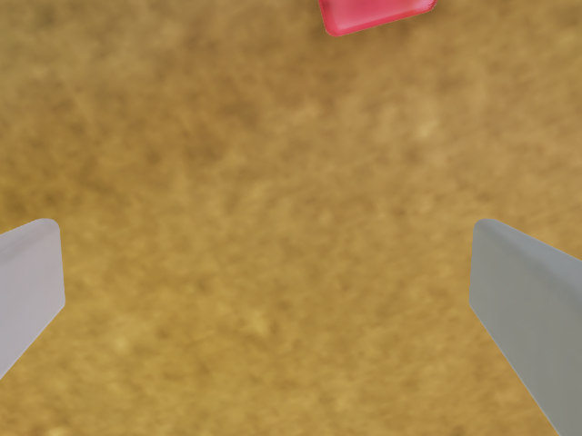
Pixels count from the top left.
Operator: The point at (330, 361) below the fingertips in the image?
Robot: yes
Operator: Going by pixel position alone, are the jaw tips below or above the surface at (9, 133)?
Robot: below
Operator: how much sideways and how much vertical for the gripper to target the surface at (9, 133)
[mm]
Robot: left: 98 millimetres, up: 13 millimetres
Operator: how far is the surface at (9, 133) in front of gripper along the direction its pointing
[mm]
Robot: approximately 121 millimetres
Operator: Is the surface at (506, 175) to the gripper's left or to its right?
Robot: right
